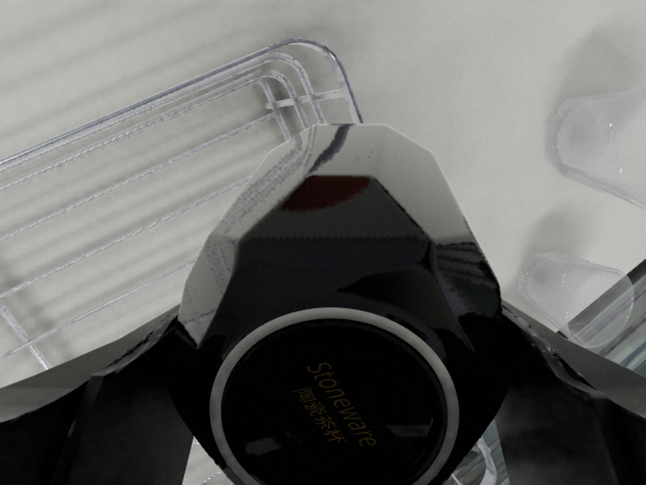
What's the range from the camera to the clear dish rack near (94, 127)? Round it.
~25 centimetres
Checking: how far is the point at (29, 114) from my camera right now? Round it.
~31 centimetres
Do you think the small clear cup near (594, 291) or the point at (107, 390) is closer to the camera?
the point at (107, 390)
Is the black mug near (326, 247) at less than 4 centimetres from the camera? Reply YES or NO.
NO
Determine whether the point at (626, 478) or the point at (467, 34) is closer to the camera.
the point at (626, 478)
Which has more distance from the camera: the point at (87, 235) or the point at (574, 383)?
the point at (87, 235)
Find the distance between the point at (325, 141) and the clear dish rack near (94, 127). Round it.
~14 centimetres
